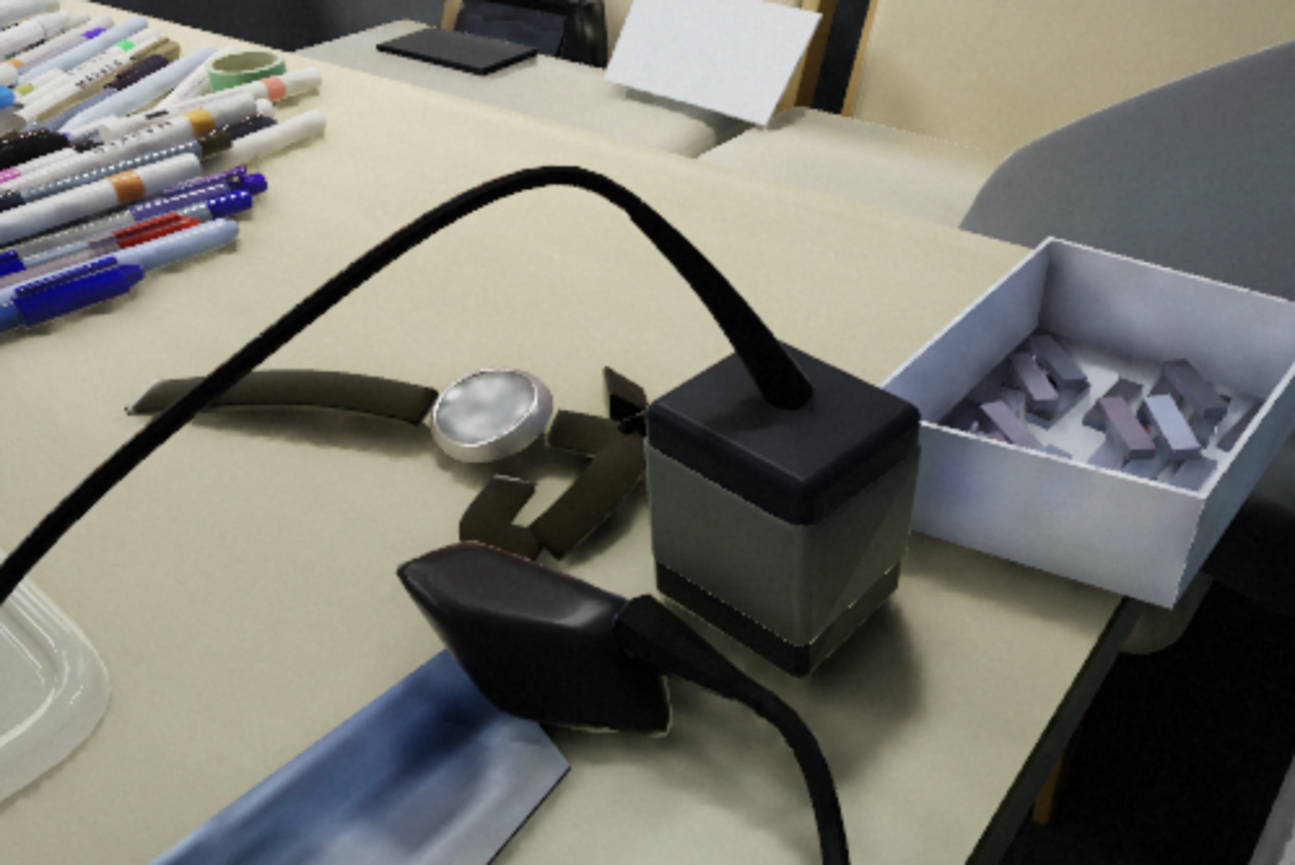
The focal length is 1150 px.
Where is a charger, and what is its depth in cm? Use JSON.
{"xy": [790, 523], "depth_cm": 25.4}
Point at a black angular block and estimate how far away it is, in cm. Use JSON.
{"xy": [494, 616], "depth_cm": 27.1}
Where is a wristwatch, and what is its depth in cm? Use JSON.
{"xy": [496, 424], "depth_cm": 35.8}
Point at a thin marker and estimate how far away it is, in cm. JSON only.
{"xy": [11, 227], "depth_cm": 47.4}
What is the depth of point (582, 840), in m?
0.252
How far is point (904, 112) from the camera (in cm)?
155.4
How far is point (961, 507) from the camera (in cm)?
31.9
